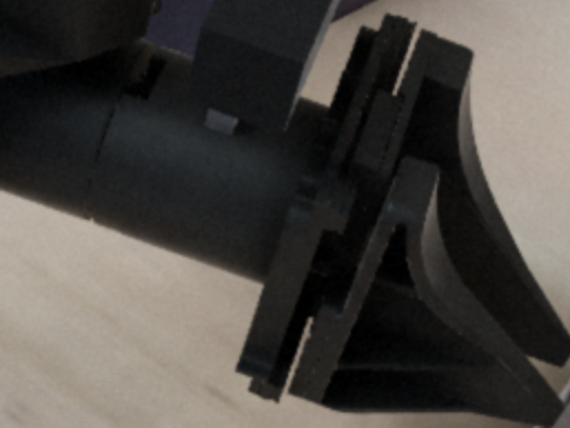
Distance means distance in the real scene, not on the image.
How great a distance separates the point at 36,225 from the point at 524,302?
24.5 centimetres

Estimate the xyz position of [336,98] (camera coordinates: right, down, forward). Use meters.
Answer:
(0.015, -0.033, 0.400)

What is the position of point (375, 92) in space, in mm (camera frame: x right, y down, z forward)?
(26, -34, 394)

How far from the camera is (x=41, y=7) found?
1.195 ft

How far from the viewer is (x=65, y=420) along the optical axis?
554mm

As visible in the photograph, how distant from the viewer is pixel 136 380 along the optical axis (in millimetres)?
559

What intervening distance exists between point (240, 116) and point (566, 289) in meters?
0.255

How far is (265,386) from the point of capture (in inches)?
16.66

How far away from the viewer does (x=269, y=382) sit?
1.383 ft

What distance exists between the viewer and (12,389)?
22.23 inches

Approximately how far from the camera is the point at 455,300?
0.402 meters

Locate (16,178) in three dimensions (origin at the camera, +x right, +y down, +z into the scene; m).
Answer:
(-0.076, -0.010, 0.407)

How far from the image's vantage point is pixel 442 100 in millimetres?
397

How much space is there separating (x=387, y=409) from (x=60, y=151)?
12.9cm

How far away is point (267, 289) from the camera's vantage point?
39.8 cm

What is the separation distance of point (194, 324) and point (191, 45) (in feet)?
0.413
